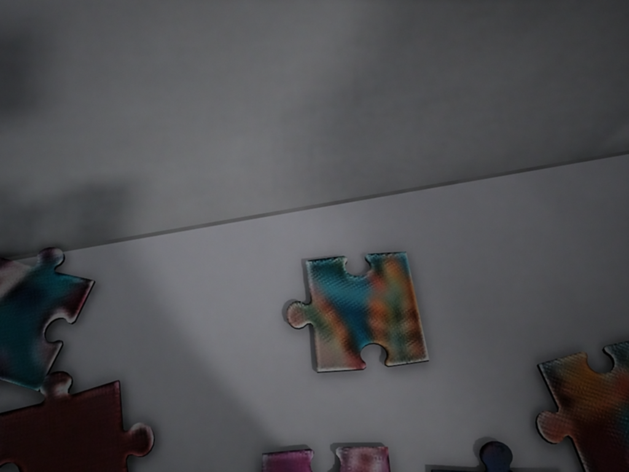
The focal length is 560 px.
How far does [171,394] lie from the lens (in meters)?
0.209

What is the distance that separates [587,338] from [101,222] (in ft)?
0.655

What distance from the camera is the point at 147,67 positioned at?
0.553 ft

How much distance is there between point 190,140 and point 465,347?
129mm

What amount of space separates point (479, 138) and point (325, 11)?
9.9 cm

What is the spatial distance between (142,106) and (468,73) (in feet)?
0.369

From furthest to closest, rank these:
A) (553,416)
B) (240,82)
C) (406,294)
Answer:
(406,294), (553,416), (240,82)

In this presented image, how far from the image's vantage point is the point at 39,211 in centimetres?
21.6

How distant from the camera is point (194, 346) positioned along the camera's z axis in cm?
21.8

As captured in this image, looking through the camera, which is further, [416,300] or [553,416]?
[416,300]

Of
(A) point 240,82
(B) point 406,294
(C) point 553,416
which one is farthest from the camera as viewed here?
(B) point 406,294

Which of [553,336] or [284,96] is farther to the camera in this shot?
[553,336]

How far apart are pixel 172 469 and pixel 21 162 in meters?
0.118

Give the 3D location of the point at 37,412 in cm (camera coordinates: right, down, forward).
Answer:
(-10.0, 6.4, 20.3)

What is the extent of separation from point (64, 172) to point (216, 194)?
0.058 meters

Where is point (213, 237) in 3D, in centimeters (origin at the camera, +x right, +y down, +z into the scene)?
(-4.4, 0.1, 24.3)

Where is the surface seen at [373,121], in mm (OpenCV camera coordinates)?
(22, -43, 212)

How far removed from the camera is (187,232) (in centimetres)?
24.4

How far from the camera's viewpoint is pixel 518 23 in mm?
184

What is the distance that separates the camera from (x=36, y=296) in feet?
0.741

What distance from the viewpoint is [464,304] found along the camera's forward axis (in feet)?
0.747

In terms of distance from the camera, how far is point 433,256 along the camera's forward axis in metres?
0.238

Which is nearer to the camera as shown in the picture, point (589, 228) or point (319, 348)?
point (319, 348)
